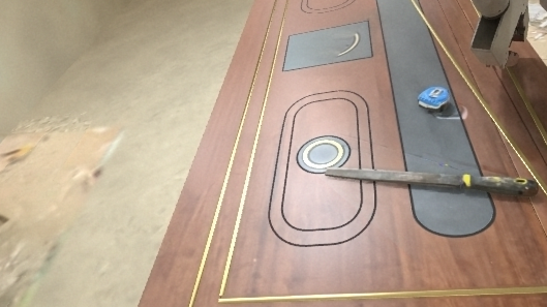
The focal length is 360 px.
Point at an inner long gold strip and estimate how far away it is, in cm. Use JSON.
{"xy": [253, 150], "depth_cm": 88.3}
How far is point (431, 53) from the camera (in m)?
0.998
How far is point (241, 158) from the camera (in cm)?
87.5
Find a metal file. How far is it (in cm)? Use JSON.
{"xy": [465, 183], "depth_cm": 65.7}
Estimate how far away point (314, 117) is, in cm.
92.0
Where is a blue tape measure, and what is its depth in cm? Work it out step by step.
Pixel: (434, 98)
Edges: (417, 99), (449, 99)
Apparent size = 449 - 417 = 32 px
Actual size ≈ 6.9 cm
Depth = focal length · actual size / apparent size = 360 · 6.9 / 32 = 77.6 cm
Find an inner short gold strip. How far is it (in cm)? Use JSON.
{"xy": [412, 293], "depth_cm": 56.2}
